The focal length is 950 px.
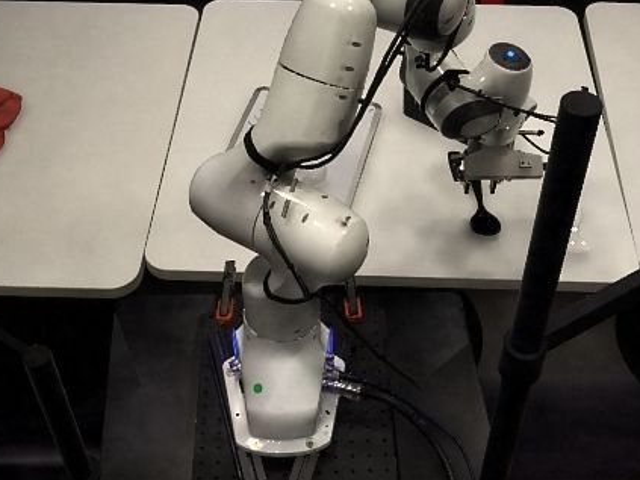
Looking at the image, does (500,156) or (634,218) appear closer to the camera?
(500,156)

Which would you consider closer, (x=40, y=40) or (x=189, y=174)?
(x=189, y=174)

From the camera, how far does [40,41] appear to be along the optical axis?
223.6 cm

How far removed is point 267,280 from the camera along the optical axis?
1.25 m

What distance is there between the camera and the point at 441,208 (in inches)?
72.29

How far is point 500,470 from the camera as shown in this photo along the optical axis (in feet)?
3.77

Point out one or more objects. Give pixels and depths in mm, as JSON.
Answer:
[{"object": "black spoon", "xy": [492, 224], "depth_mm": 1795}]

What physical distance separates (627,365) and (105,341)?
4.528 ft

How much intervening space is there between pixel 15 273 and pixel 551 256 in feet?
3.81

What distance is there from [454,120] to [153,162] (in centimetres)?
71.4

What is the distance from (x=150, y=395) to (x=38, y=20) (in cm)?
118.7

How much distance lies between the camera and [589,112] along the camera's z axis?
0.76 meters

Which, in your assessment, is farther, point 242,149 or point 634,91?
point 634,91

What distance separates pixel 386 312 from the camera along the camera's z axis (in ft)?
5.27

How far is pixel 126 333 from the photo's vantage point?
158.1 centimetres

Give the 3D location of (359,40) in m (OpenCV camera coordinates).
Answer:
(0.046, -0.233, 1.106)

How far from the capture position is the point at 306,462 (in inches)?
53.97

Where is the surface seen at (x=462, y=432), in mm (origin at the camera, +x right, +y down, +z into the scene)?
(217, 294, 1442)
